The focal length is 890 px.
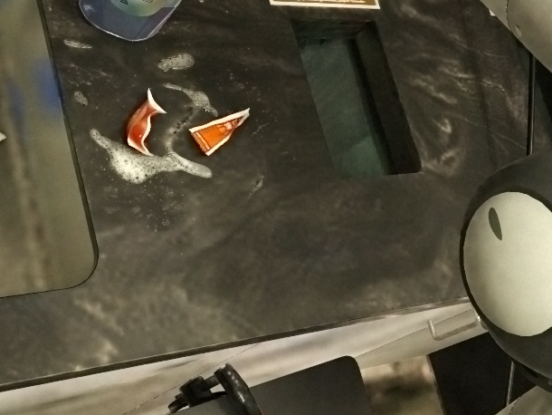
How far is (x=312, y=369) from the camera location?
45.46 inches

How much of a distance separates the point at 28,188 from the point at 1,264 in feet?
0.332

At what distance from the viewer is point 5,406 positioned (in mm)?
1039

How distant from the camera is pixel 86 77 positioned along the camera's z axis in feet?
3.342

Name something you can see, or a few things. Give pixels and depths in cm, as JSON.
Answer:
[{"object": "red orange sauce packet", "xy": [138, 133], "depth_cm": 101.6}]

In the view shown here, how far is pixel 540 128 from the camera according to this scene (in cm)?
136.3

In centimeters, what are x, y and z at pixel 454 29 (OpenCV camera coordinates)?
(26.7, -26.5, 135.0)

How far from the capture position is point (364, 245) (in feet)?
3.675

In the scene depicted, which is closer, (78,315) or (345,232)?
(78,315)

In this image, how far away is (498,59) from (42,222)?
2.390 feet

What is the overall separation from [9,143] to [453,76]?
63.2 centimetres

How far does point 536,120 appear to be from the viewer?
1365 millimetres

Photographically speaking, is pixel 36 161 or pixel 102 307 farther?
pixel 36 161

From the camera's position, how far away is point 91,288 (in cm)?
92.8

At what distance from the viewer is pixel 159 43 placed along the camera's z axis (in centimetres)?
108.5

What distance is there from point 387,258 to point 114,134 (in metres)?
0.374

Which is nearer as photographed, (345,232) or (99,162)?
(99,162)

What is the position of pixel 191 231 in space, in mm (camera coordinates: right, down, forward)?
(-96, 27, 1010)
